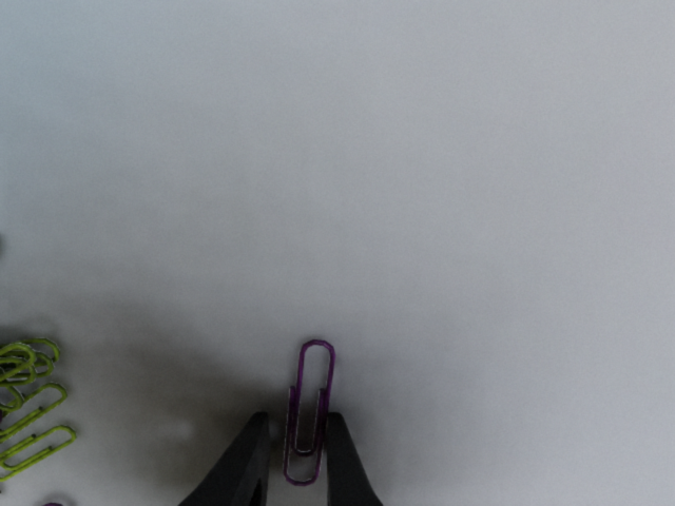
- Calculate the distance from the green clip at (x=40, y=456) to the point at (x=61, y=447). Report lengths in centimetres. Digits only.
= 0.8
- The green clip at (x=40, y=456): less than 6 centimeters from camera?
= no
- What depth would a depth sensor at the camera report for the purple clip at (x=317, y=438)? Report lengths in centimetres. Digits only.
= 12.4
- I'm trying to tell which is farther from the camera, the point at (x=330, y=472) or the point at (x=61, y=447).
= point at (x=61, y=447)
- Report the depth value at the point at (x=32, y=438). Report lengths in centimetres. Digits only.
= 12.4
